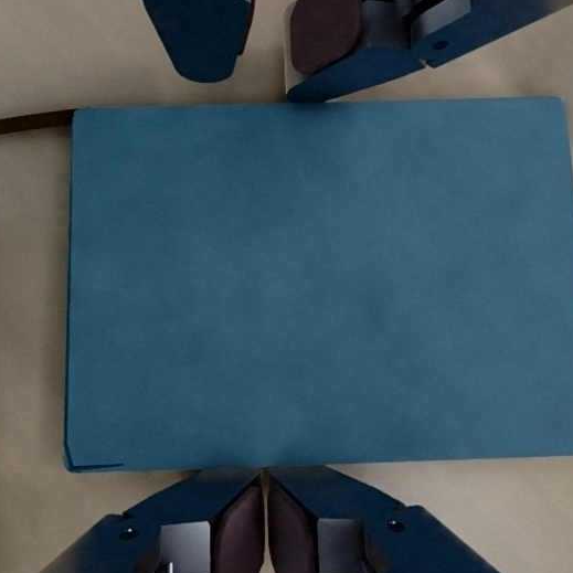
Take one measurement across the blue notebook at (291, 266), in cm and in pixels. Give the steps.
Real size ~ 15.0 cm
Edge pixels: (286, 102), (298, 465)
Apparent size = sqrt((298 - 286)**2 + (465 - 102)**2) = 363 px
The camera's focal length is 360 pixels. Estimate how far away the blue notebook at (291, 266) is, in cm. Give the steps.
Depth = focal length * real size / apparent size = 360 * 15.0 / 363 = 14.9 cm
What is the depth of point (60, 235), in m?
0.165
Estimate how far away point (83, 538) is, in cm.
10.0
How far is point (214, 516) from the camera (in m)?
0.111
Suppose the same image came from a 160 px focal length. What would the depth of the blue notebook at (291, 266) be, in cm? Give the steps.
Depth = focal length * real size / apparent size = 160 * 15.0 / 363 = 6.6 cm
